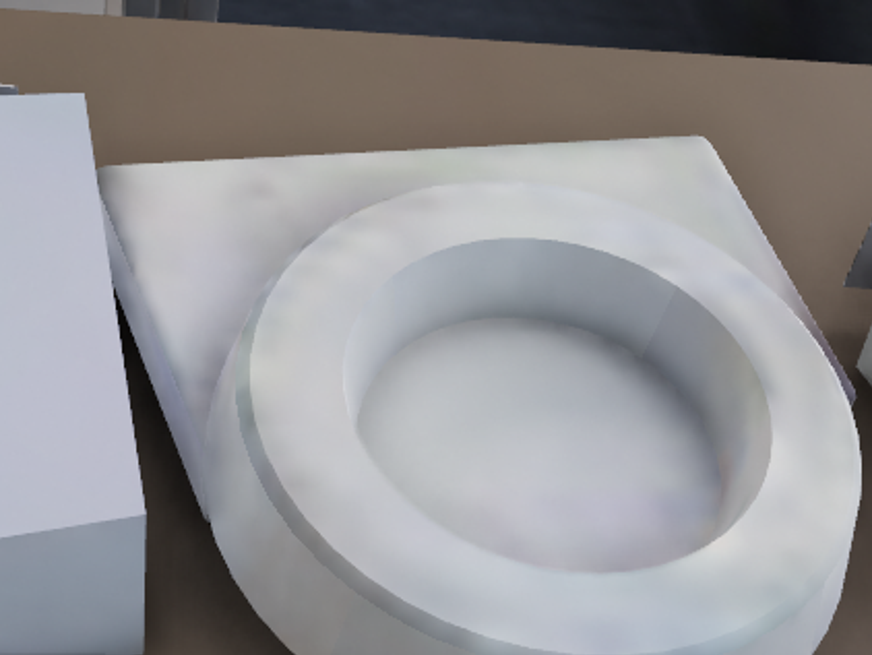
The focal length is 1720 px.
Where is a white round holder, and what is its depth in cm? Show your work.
Pixel: (401, 408)
Edges: (184, 465), (857, 430)
Size in the image = √((857 − 184)² + (465 − 430)²) = 674 px
Actual size ≈ 10.9 cm
Distance = focal length × actual size ÷ size in the image = 1720 × 10.9 ÷ 674 = 27.8 cm
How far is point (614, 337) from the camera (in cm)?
30.9
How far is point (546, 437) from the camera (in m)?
0.291
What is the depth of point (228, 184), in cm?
31.3
